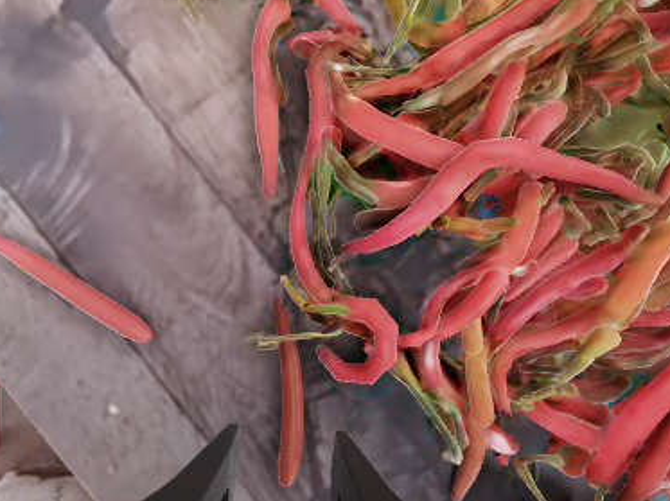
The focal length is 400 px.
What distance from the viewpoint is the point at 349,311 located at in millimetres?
137

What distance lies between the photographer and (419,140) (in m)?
0.13

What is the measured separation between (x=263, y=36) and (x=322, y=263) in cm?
8.2

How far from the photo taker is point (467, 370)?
0.15m

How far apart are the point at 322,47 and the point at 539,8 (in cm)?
6.8

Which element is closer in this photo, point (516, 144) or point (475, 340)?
point (516, 144)

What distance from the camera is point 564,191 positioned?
13.8 cm

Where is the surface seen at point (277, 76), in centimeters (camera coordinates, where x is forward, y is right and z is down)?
(13.8, -2.1, -5.9)

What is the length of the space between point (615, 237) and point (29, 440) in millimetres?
1106

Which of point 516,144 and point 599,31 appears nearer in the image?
point 516,144

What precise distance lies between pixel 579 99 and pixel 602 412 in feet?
0.35

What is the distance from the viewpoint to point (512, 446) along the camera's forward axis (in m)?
0.15

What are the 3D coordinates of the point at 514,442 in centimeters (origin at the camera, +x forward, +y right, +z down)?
(15.0, 6.4, 7.0)

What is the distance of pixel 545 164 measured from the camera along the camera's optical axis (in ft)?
0.38

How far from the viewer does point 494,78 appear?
0.445 ft

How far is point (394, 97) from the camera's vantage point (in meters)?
0.15
